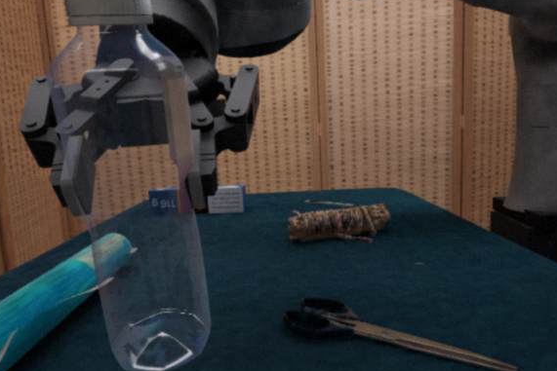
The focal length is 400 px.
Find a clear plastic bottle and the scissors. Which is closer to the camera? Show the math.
Clear plastic bottle: pixel (134, 204), depth ≈ 16.8 cm
Scissors: pixel (377, 332), depth ≈ 32.9 cm
Comparison: 16.8 < 32.9
Closer to the camera: clear plastic bottle
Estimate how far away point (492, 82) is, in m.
1.458
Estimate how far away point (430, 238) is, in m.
0.614
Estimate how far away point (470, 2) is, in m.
0.685
